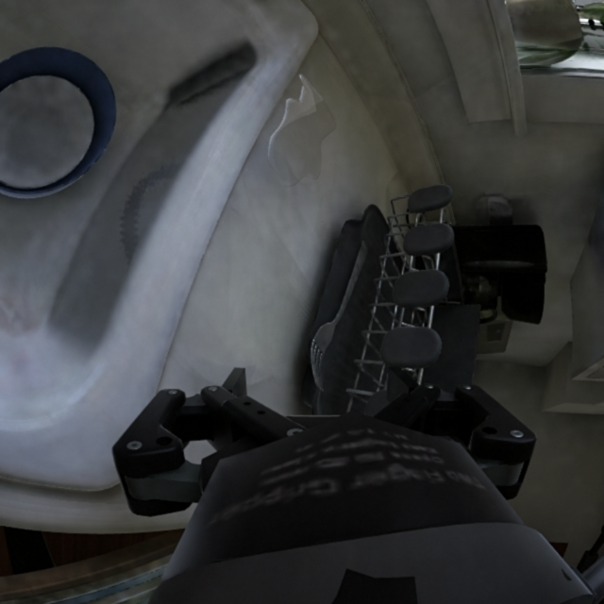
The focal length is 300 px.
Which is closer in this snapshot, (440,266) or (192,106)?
(192,106)

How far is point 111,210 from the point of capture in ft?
0.73

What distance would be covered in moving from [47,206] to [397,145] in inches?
23.13

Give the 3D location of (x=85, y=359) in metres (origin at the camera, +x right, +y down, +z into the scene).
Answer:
(-0.127, 0.034, 0.144)

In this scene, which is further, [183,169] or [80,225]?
[80,225]

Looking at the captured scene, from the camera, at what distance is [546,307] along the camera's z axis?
938 mm

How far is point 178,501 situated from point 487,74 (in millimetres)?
581

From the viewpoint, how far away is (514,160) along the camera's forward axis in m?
0.46

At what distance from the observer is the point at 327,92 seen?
335mm

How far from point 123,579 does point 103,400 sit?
26.1cm

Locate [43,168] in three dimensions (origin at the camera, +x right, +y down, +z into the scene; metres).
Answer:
(-0.277, -0.143, 0.218)

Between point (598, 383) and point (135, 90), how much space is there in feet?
6.13

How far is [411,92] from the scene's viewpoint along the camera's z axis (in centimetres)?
41.8

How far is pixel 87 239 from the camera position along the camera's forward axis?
0.23 meters

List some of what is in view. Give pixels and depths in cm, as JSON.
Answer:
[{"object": "silver fork", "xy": [324, 331], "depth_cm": 29.7}, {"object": "round dish", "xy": [64, 121], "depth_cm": 22.4}]

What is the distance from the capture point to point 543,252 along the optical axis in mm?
483

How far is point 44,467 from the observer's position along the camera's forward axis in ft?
0.32

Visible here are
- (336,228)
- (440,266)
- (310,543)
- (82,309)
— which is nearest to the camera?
(310,543)
